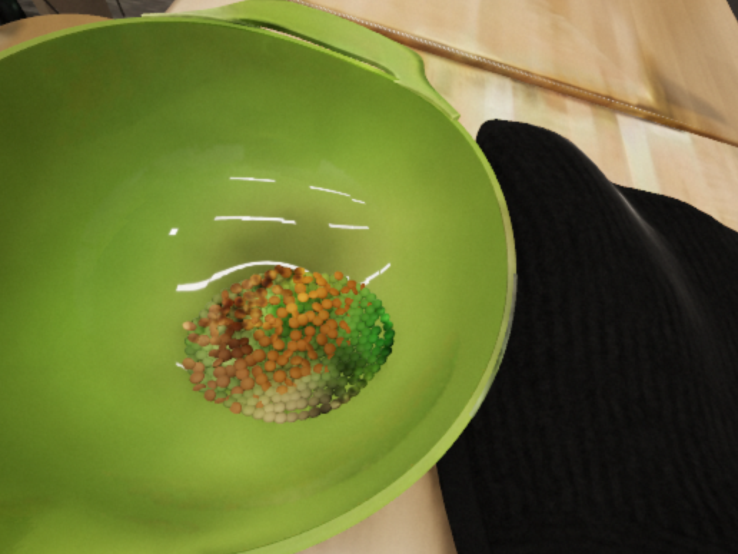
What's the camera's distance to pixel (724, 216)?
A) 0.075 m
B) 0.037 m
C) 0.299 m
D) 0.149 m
C) 0.299 m
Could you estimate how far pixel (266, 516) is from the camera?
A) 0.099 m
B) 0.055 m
A) 0.099 m
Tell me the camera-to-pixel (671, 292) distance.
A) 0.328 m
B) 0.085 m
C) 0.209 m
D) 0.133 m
C) 0.209 m
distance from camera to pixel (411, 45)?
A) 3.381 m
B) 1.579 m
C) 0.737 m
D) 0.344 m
D) 0.344 m
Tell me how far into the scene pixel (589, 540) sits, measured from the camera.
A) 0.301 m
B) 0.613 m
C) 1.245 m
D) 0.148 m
D) 0.148 m
